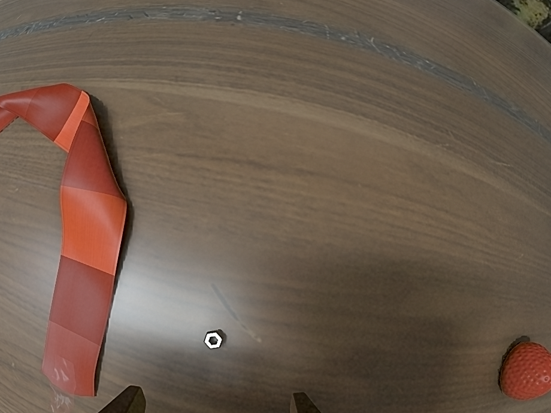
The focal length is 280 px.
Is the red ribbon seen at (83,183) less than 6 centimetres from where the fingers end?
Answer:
no
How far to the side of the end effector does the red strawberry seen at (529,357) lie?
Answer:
right by 19.5 centimetres
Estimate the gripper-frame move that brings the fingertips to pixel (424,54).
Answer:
right by 15.7 centimetres, up by 16.7 centimetres, forward by 13.7 centimetres
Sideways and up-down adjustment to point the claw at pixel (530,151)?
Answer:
right by 26.7 centimetres, up by 10.0 centimetres
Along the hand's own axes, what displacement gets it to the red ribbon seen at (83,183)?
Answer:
left by 7.5 centimetres, up by 6.6 centimetres, forward by 6.8 centimetres
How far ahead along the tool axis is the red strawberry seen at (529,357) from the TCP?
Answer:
about 0.8 centimetres
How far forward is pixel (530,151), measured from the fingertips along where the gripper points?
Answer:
about 10.2 centimetres
